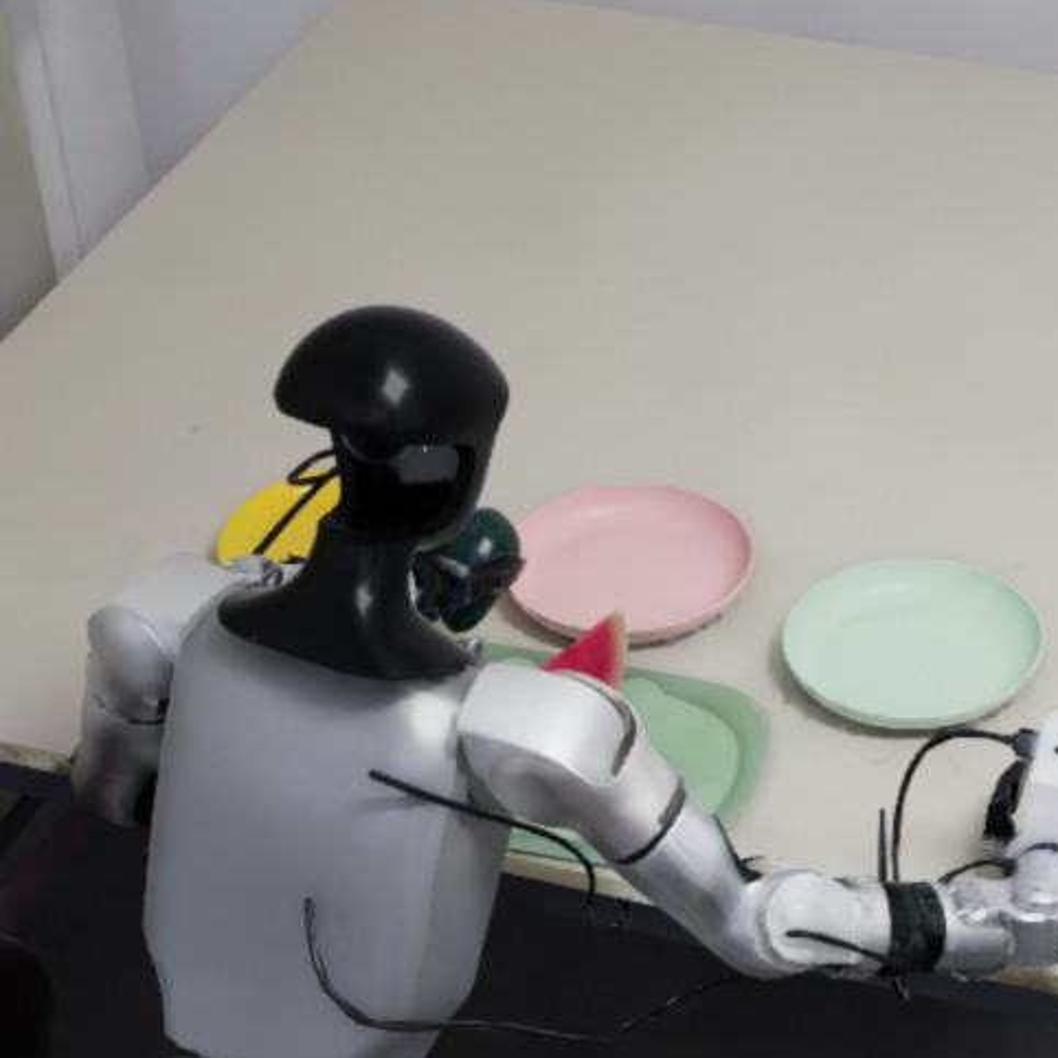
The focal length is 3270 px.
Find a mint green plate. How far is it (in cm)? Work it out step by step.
Position in the image: (874, 628)
Endpoints: (781, 644), (1042, 644)
Apparent size = 1042 − 781 = 261 px
True size ≈ 19.2 cm
Depth = focal length × true size / apparent size = 3270 × 19.2 / 261 = 240.6 cm
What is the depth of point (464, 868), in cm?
199.2
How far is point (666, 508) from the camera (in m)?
2.56
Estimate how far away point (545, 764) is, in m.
1.92
